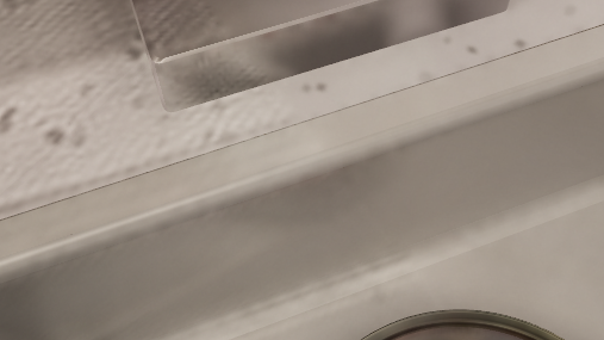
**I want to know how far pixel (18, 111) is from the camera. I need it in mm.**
It's 157 mm away.

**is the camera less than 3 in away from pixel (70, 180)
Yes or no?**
No.

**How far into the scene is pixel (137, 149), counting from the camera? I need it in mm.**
That's 151 mm.

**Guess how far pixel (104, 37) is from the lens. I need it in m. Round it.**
Close to 0.17 m.

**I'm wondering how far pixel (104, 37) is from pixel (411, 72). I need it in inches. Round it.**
It comes to 3 in.

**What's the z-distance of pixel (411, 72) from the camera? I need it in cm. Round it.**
Pixel (411, 72) sits about 16 cm away.

